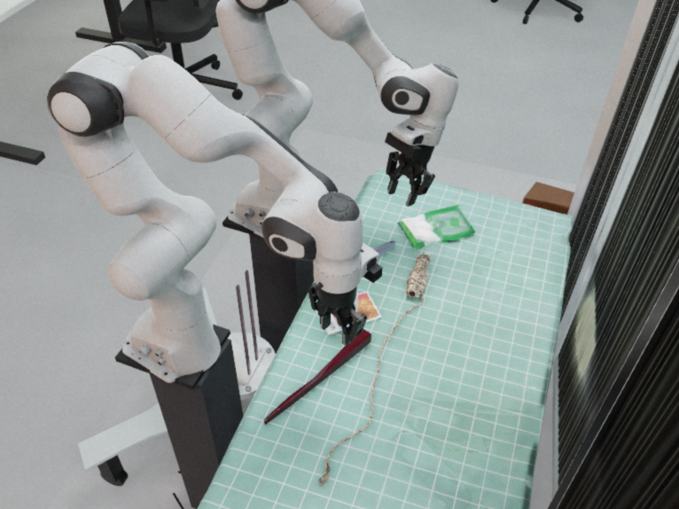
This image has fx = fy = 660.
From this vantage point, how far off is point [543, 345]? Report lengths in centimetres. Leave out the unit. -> 156
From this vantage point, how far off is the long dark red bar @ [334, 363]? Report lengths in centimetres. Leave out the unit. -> 149
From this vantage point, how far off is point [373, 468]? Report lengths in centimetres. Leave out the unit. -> 133
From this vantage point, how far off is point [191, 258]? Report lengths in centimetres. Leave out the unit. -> 130
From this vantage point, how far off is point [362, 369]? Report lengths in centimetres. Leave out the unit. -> 151
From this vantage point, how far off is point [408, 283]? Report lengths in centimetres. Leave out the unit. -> 167
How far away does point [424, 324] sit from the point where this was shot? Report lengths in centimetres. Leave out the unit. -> 160
